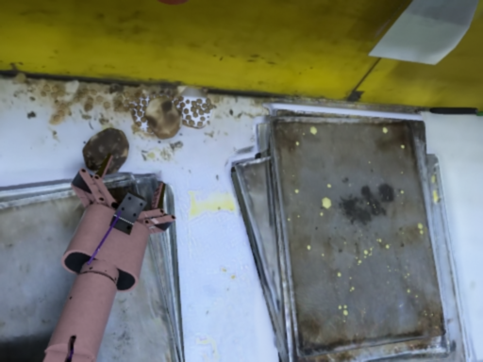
Depth reading at the trays located at column 245, row 218? A rough figure will do. 80cm
Width of the mottled tan disc located at column 160, row 112 please. A rough figure will do. 8cm
If I drew a straight line from the mottled tan disc located at column 160, row 112 to the black knife handle located at column 474, row 109, how long would it be? A rough figure will do. 64cm
What's the distance from my viewpoint to the black knife handle located at column 474, row 109? A rough figure will do. 91cm
